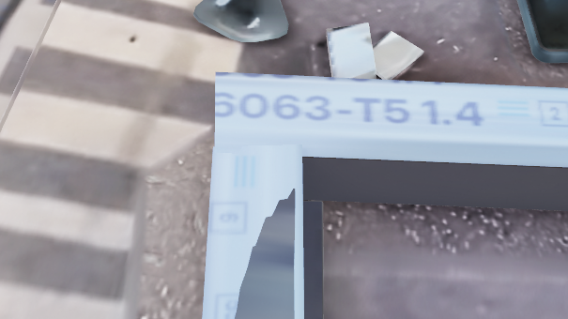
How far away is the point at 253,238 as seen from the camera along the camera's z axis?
470mm

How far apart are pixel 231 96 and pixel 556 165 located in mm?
203

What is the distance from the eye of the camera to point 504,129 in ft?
1.708

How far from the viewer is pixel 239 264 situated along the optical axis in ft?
1.512

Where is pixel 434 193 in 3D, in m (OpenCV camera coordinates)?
(0.095, 0.022, 0.536)

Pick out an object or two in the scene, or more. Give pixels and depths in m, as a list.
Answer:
- black phone (557,17): 0.642 m

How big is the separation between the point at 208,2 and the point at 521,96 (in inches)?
9.64

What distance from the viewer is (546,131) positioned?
1.708 ft

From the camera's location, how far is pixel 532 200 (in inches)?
21.25

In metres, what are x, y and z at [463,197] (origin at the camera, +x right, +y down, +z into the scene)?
(0.115, 0.024, 0.539)

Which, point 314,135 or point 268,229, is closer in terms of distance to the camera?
point 268,229

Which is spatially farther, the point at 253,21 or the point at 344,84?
the point at 253,21

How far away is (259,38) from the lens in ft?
2.052

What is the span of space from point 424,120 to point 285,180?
0.321 ft

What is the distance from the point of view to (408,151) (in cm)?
50.9

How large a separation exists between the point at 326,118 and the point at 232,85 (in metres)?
0.062

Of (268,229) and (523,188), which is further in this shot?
(523,188)

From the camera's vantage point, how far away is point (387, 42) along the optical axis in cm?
63.0
